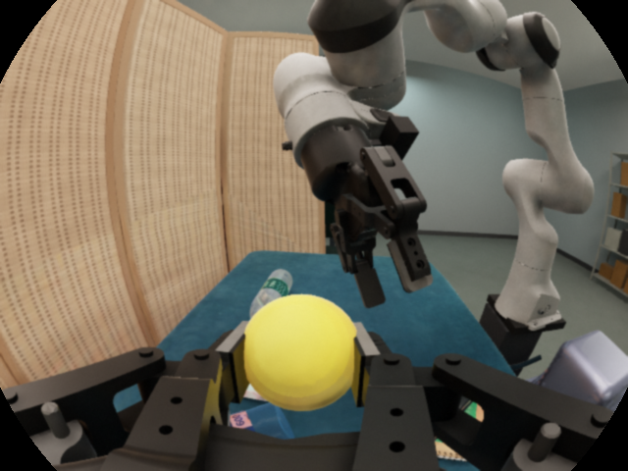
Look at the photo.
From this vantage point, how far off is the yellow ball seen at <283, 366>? 70 mm.
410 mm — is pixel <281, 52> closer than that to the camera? Nope.
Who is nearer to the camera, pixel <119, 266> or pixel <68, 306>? Pixel <68, 306>.
